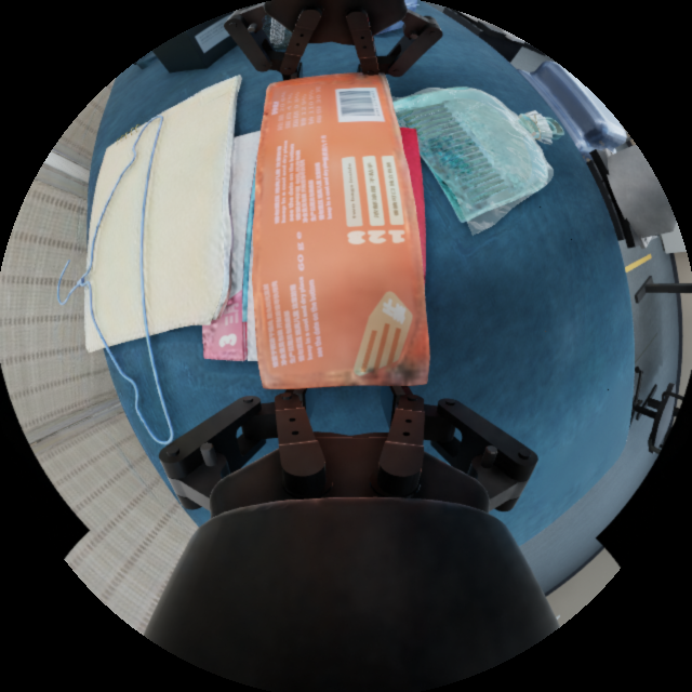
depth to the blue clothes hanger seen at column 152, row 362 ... 17.8 centimetres
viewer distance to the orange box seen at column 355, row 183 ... 10.9 centimetres
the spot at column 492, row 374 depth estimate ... 19.4 centimetres
